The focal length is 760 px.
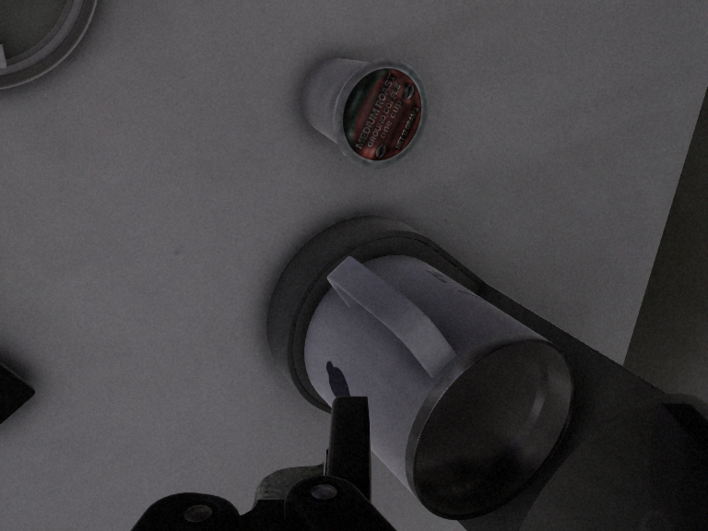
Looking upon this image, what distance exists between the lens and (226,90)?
1.120 ft

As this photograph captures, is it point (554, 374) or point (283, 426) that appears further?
point (283, 426)

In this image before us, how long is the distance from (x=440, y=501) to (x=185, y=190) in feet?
0.595

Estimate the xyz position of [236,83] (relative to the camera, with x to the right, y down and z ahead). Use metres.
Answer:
(-0.053, -0.082, 0.343)

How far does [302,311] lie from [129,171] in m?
0.105

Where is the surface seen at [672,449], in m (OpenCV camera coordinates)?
(0.063, 0.037, 0.150)

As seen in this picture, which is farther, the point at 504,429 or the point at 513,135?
the point at 513,135

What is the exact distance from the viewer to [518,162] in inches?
17.69

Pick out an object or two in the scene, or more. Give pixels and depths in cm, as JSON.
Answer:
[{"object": "small container", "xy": [386, 129], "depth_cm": 33.9}, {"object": "white mug", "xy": [473, 392], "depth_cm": 38.8}]

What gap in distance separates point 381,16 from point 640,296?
31.4 centimetres

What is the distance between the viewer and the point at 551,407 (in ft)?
1.152

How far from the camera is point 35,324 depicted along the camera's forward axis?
336mm

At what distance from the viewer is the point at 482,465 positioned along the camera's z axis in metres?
0.359

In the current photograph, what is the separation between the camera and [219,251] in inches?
14.55

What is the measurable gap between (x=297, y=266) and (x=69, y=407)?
12.7cm

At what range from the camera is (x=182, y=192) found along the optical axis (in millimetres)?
349

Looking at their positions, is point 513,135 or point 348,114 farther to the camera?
point 513,135

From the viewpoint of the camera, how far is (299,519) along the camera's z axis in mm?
110
